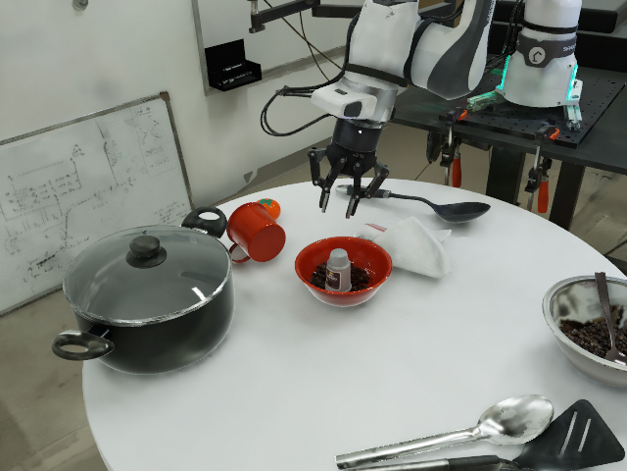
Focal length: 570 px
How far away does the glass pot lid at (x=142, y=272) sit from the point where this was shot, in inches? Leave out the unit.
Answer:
31.9
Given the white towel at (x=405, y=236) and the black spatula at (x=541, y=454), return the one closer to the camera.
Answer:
black spatula
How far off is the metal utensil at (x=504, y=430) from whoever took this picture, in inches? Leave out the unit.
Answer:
28.5
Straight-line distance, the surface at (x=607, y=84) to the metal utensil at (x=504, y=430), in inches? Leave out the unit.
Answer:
42.6
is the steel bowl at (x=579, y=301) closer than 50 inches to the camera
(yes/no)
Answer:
yes
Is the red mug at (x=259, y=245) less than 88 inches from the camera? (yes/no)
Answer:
yes
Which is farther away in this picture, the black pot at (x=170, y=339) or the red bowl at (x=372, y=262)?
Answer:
red bowl
